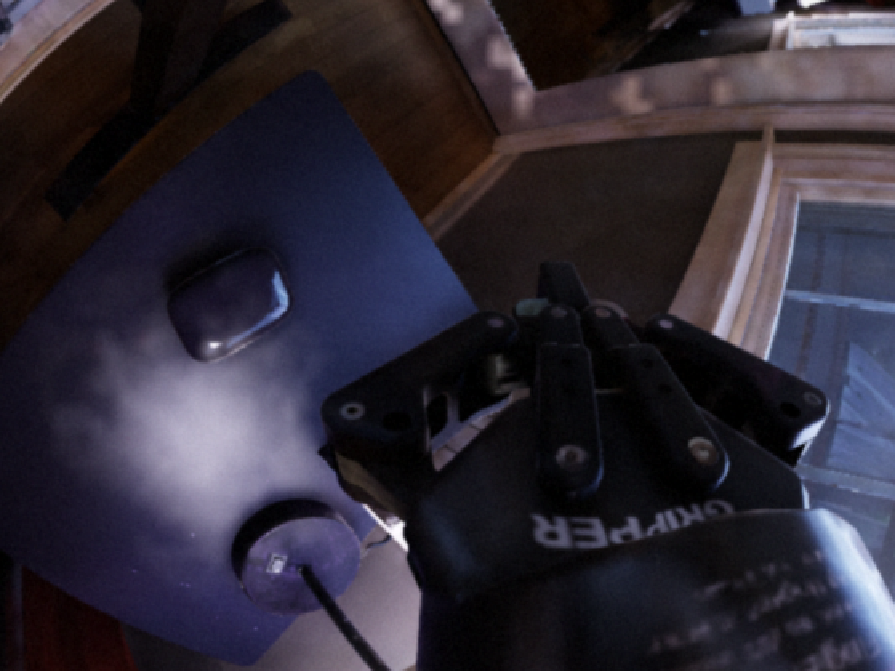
Lateral offset, tool tip to the lamp seen at [309, 558], in millimetres?

Left 172 millimetres.

Lateral offset, tool tip to point [282, 383], in millimetres?

Left 185 millimetres.

Lateral offset, tool tip to point [345, 543], in millimetres?

Left 145 millimetres.

Lateral offset, tool tip to point [58, 321], in millimetres?

Left 312 millimetres.

In the wrist camera's image, what's the vertical gap between the lamp seen at [309, 558] and the gripper's pointing direction, in millimetres?

Down 278 millimetres.

